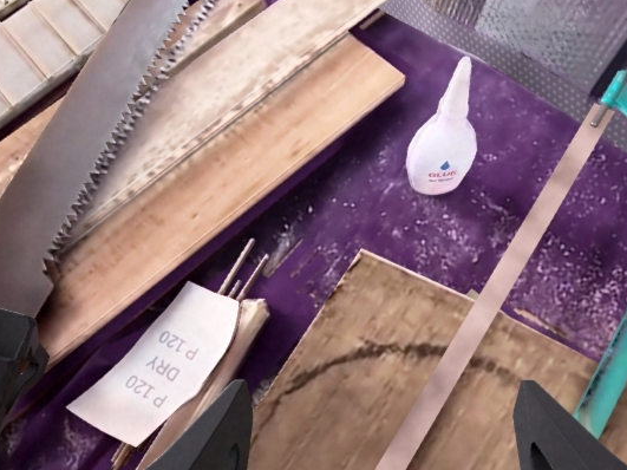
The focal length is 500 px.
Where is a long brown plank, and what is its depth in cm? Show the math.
Location: (163, 245)
Edges: (174, 163), (226, 227)
Size in the image = sqrt((226 - 174)^2 + (227 - 163)^2) = 82 px
Actual size: about 6.1 cm
Distance from the camera = focal length * actual size / size in the image = 500 * 6.1 / 82 = 37.2 cm
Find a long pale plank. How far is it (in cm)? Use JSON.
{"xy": [164, 134], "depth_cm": 35.8}
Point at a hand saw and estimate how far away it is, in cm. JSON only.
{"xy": [32, 213], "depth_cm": 32.7}
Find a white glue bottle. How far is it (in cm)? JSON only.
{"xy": [441, 162], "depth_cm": 32.6}
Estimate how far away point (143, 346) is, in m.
0.33
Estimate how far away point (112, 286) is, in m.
0.33
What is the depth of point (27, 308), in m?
0.31
